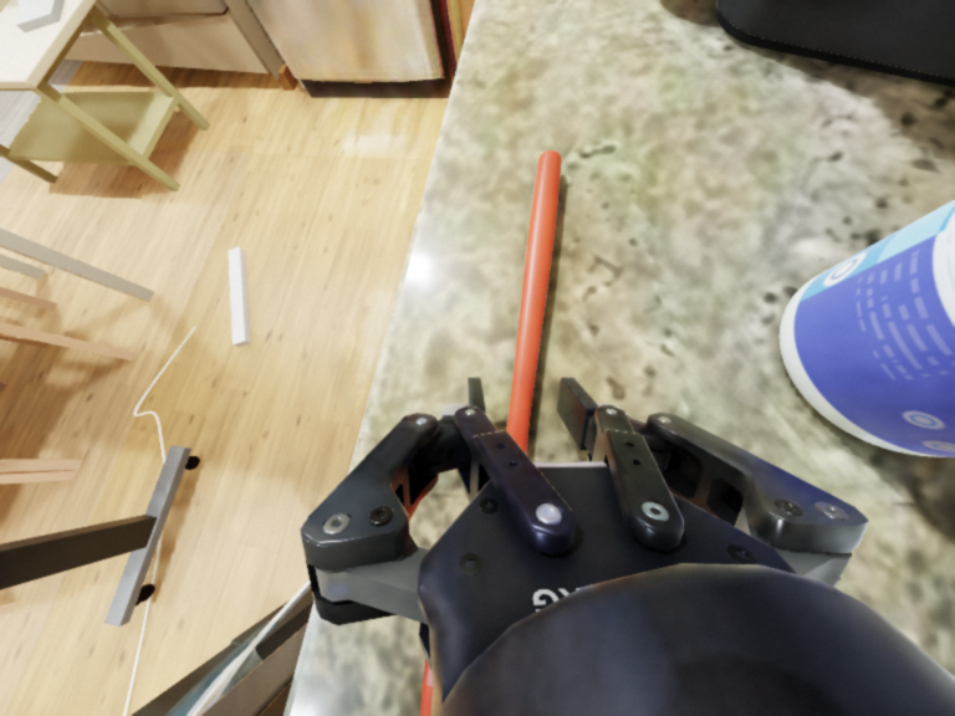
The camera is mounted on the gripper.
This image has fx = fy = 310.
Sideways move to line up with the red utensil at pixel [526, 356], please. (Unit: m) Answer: 0.006 m to the right
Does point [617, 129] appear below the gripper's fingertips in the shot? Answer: no
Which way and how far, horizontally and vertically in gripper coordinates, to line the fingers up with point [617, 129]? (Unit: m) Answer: 0.087 m to the right / 0.160 m up
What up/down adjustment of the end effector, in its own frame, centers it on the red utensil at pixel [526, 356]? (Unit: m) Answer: 0.016 m up
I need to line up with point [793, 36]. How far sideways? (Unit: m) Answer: 0.206 m to the right
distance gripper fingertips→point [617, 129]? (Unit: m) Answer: 0.215 m
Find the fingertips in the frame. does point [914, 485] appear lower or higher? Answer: lower
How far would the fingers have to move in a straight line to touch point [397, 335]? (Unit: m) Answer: 0.093 m
